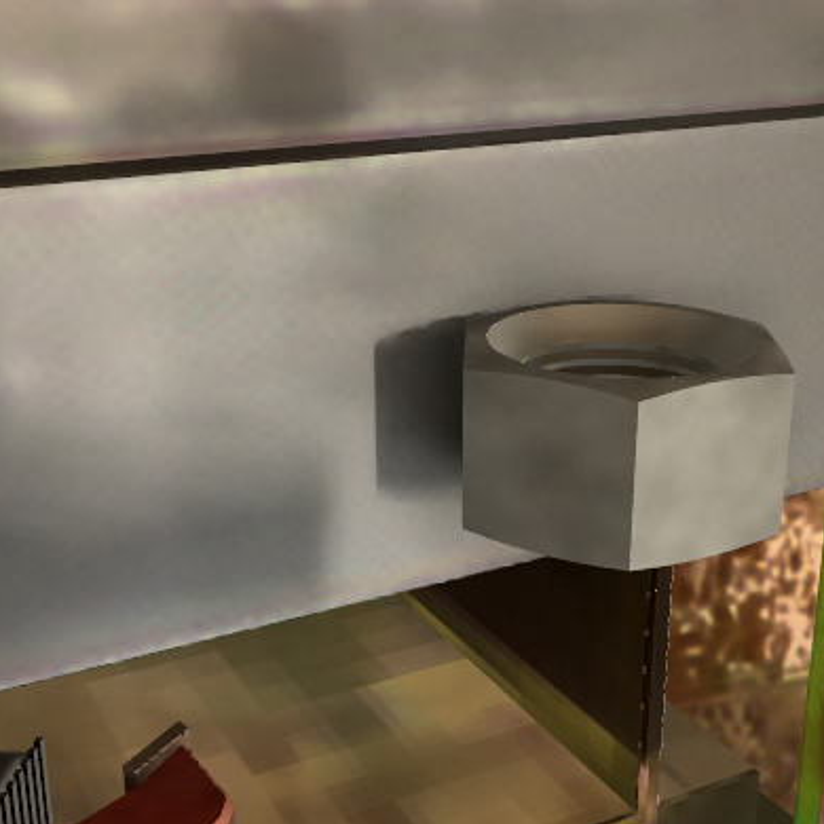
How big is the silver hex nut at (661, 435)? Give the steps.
True size ≈ 3.3 cm
Opposite edges: (463, 435), (789, 435)
Apparent size = 789 - 463 = 326 px
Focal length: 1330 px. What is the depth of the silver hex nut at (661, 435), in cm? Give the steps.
Distance from the camera = focal length × true size / apparent size = 1330 × 3.3 / 326 = 13.5 cm
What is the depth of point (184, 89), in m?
0.14
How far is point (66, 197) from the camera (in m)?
0.13
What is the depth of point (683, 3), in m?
0.16
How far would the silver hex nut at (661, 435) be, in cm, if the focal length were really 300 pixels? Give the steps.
Distance from the camera = focal length × true size / apparent size = 300 × 3.3 / 326 = 3.0 cm
